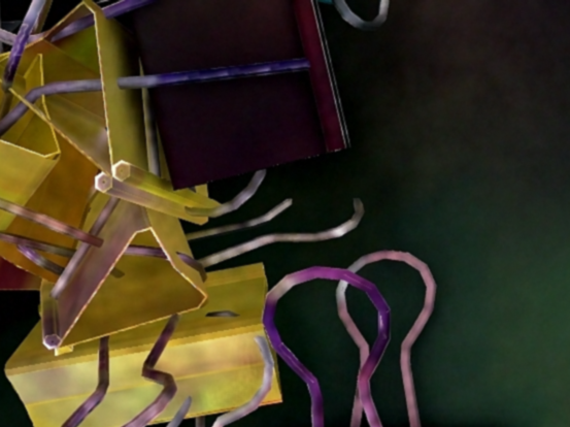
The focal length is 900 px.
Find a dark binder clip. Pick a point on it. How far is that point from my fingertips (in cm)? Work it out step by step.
Where the fingertips would meet: pixel (286, 397), depth ≈ 7.9 cm
Dark binder clip: pixel (225, 83), depth ≈ 13.0 cm
Ahead = object depth − fingertip depth = 13.0 − 7.9 = 5.1 cm
Right of the fingertips ≈ -0.7 cm
Down from the fingertips ≈ -4.0 cm
Straight-line distance = √(ahead² + right² + down²) = √(5.1² + (-0.7)² + (-4.0)²) = 6.5 cm
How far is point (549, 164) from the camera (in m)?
0.155
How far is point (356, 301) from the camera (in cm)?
16.1
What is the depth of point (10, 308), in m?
0.189
